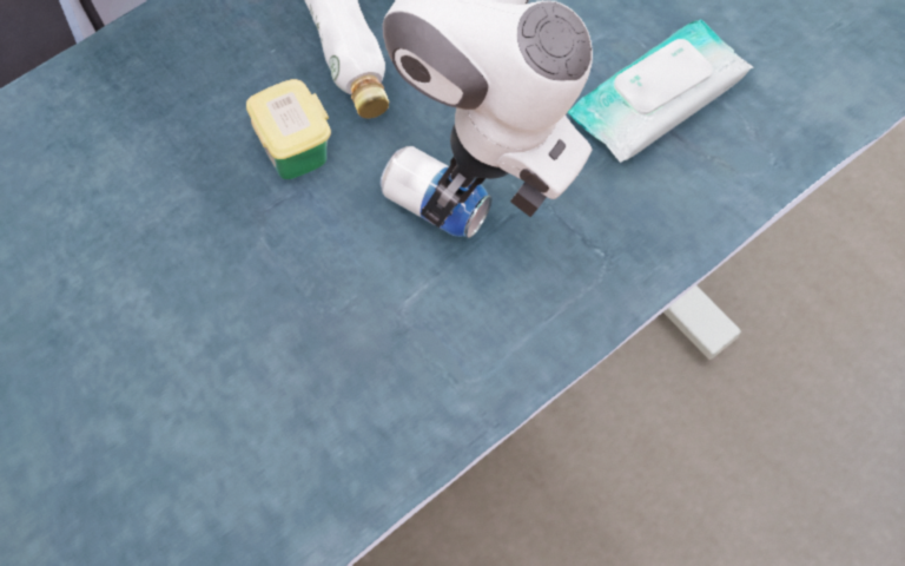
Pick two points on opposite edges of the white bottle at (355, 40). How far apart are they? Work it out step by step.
Actual span ≈ 6.1 cm
Edge pixels: (324, 53), (373, 34)
Apparent span = √((373 − 324)² + (53 − 34)²) = 53 px
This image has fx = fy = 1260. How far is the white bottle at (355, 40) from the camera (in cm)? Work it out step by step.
Depth = focal length × actual span / apparent span = 1260 × 6.1 / 53 = 145.0 cm
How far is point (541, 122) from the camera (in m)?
1.097
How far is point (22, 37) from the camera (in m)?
1.627
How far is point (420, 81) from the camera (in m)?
1.105
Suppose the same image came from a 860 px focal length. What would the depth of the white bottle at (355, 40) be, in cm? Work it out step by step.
Depth = focal length × actual span / apparent span = 860 × 6.1 / 53 = 99.0 cm
